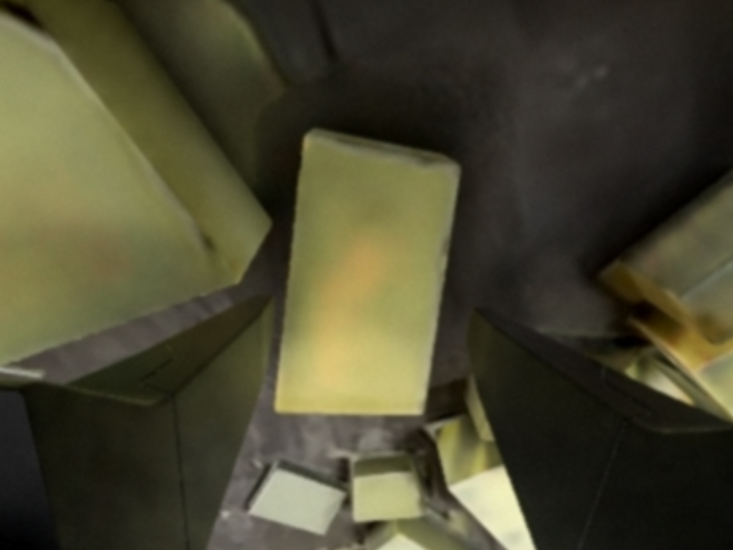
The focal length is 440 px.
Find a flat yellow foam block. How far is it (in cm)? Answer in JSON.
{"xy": [384, 239], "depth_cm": 9.4}
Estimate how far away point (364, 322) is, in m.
0.102
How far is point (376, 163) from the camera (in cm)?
8.8
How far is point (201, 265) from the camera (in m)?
0.074
